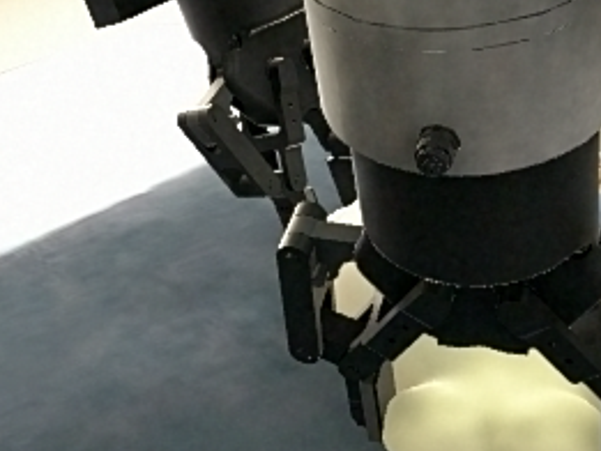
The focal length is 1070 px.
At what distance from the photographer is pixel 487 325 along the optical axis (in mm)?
368

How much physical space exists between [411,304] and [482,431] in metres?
0.078

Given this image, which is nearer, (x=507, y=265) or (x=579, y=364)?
(x=507, y=265)

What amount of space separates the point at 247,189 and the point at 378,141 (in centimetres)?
25.6

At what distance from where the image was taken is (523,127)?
27.6 centimetres

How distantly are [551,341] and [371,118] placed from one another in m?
0.114

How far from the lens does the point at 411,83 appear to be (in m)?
0.271

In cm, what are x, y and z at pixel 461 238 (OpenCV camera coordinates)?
(4.6, 0.3, 30.9)

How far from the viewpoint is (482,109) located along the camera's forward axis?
271mm

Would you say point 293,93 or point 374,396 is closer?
point 374,396

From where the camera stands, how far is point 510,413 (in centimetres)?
40.8

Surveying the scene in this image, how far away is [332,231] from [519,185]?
3.64 inches

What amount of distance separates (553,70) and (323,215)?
13.3 cm

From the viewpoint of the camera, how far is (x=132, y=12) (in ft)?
1.827

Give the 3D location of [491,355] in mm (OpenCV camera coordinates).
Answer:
(75, 51, 433)

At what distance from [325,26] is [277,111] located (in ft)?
0.851

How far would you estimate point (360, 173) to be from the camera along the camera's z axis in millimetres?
323

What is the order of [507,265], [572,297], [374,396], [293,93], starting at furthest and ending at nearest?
[293,93] > [374,396] > [572,297] > [507,265]

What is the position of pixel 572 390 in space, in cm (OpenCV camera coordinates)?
(10.4, 6.2, 42.2)

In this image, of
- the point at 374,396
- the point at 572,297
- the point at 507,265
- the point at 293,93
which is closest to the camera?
the point at 507,265

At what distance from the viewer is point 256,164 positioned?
1.738 ft

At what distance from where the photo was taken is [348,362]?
1.310 feet
